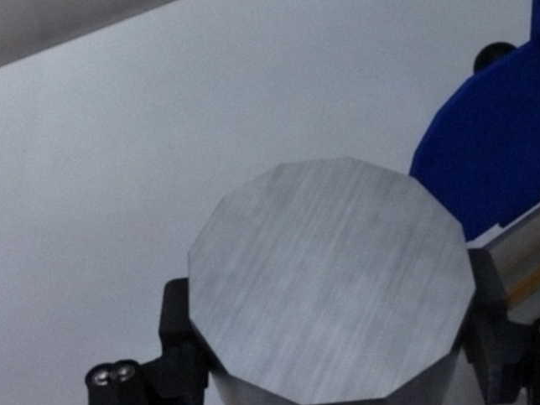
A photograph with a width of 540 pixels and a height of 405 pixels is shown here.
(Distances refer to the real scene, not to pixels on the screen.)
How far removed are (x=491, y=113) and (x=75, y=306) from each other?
0.285 metres

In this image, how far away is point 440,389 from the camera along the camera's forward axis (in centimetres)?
16.1

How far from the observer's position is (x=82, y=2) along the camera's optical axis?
0.609 m

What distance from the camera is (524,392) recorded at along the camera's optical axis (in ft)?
1.021

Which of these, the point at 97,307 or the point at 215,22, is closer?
the point at 97,307

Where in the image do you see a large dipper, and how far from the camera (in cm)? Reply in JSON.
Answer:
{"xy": [277, 312], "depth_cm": 15.5}

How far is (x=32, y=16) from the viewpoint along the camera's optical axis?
23.47 inches

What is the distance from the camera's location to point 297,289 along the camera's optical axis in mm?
158

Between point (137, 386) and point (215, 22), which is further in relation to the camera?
point (215, 22)

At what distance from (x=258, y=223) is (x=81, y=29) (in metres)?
0.499

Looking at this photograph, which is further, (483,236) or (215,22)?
(215,22)

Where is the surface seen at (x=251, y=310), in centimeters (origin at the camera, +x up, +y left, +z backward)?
(-2.2, 0.4, -15.6)

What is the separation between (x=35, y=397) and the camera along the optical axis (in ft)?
1.461

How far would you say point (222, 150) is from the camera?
21.53 inches

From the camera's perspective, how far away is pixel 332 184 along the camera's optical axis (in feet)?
0.566

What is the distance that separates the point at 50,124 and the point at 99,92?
43mm

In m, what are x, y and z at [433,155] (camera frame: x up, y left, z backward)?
(0.018, -0.063, -0.302)

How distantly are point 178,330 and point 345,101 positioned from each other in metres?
0.423
